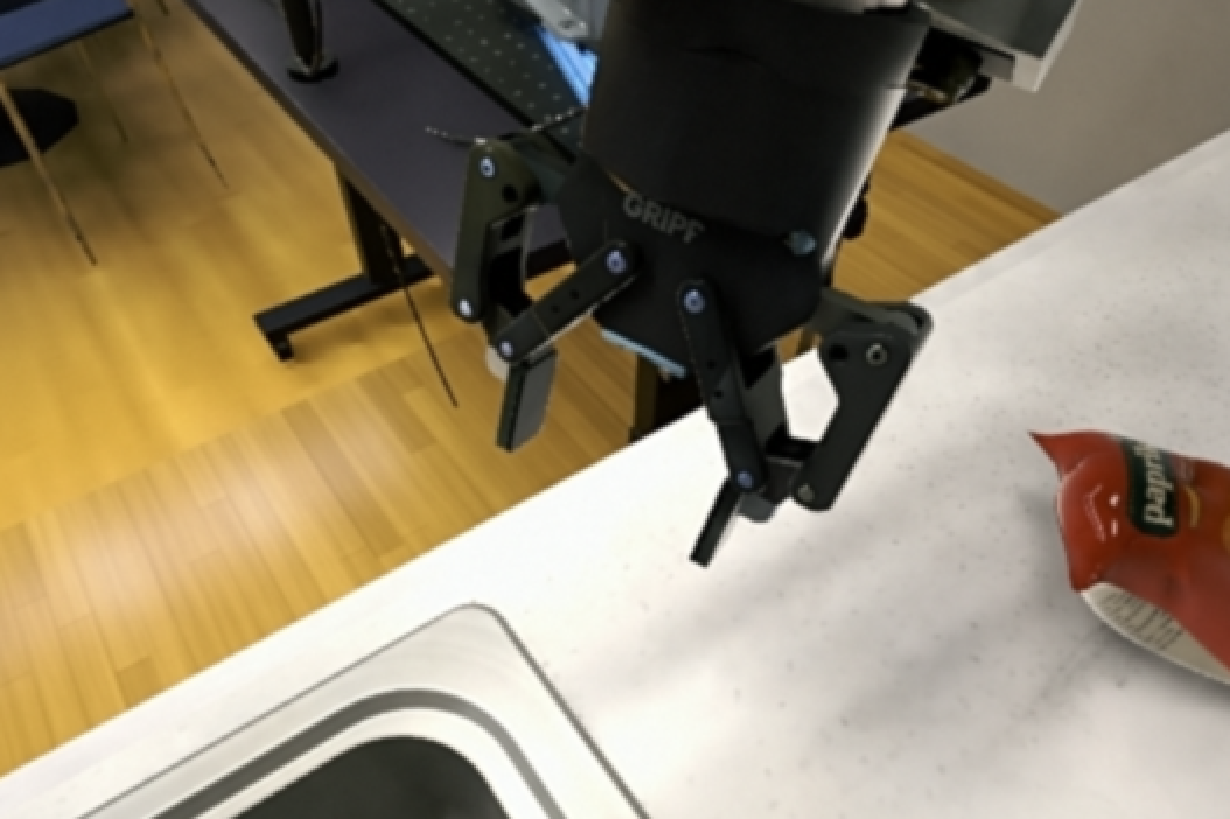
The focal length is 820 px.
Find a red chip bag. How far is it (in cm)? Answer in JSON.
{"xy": [1221, 547], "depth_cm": 38.7}
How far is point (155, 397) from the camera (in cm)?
175.7
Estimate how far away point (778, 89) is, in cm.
17.4
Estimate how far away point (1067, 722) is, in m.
0.40
